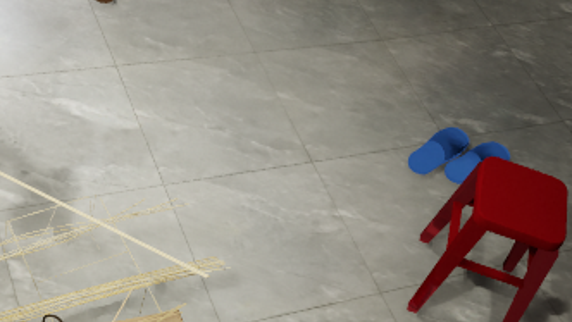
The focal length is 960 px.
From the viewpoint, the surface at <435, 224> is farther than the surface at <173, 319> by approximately eighty-three centimetres.
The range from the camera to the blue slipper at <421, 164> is three hundred twenty-two centimetres.
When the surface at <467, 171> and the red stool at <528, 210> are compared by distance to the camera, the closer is the red stool at <528, 210>.
